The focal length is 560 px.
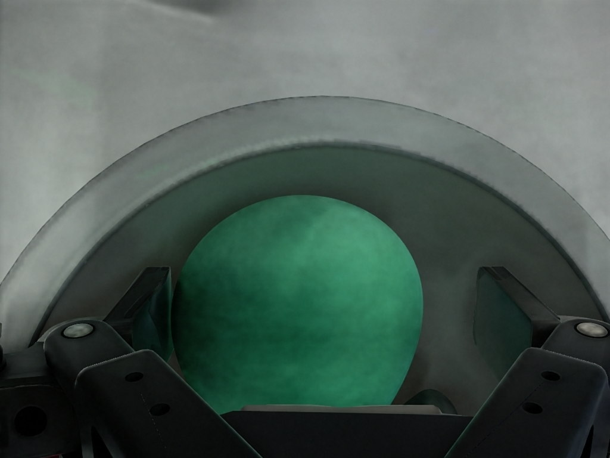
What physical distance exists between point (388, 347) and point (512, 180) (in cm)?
5.1

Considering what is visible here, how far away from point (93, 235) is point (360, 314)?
2.39 inches

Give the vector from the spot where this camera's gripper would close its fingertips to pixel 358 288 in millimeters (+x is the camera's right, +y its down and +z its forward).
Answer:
(6, -4, -39)

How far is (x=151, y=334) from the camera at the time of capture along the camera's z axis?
123mm

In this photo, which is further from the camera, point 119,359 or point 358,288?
point 358,288

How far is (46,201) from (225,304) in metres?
0.05

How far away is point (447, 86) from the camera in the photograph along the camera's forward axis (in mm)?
137

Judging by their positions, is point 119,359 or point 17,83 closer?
point 119,359

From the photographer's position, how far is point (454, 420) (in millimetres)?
78

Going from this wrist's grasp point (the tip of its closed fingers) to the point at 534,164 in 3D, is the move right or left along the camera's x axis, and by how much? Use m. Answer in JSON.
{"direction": "right", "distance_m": 0.051}

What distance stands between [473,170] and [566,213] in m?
0.03

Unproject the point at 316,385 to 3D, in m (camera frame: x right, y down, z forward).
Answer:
(0.002, 0.033, 0.117)

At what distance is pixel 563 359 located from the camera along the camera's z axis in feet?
0.26

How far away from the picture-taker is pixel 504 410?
0.225 ft

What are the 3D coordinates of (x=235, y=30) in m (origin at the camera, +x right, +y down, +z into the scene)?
(-0.017, -0.047, 0.133)

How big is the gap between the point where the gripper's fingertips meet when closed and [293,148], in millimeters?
45

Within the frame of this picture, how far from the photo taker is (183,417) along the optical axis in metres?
0.07

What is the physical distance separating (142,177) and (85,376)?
0.189 feet

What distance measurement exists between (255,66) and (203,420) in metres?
0.09

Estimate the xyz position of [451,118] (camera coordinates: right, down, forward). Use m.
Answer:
(0.036, -0.027, 0.136)

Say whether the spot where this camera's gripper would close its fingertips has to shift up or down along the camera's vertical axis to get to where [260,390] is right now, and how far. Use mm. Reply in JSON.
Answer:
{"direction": "down", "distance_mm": 18}

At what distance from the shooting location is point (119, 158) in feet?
0.41

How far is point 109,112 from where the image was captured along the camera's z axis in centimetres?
12.7

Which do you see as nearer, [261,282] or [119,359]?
[119,359]

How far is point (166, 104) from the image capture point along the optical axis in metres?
0.13
